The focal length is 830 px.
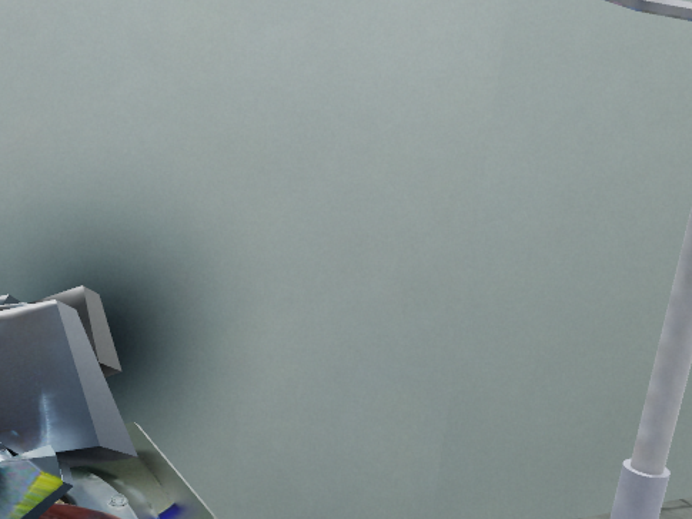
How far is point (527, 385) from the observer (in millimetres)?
1435

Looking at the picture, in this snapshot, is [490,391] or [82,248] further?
[490,391]

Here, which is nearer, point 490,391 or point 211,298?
point 211,298

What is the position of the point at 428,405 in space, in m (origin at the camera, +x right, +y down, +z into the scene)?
(0.128, 0.235, 1.340)

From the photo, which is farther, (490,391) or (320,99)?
(490,391)

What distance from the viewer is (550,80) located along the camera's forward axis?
4.281ft

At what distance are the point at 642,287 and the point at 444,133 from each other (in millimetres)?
505

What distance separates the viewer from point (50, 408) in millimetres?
476

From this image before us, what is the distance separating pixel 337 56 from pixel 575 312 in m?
0.615

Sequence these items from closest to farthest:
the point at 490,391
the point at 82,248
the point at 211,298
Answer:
the point at 82,248 → the point at 211,298 → the point at 490,391

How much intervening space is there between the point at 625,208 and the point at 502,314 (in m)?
0.265

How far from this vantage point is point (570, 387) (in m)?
1.485

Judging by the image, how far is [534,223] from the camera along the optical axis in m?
1.356

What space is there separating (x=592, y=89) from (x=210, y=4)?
616mm

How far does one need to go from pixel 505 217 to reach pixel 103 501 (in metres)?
0.815

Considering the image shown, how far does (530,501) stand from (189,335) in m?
0.750

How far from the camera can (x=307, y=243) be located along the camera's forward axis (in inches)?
45.74

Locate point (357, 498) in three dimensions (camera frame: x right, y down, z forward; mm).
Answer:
(19, 383, 1313)

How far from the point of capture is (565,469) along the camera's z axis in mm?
1533

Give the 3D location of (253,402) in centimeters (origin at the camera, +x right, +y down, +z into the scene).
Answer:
(-13.3, 20.7, 117.6)

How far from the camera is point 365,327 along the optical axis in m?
1.244

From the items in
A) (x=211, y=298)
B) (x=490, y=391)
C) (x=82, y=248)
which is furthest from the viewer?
(x=490, y=391)

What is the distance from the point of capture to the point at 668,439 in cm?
56.5
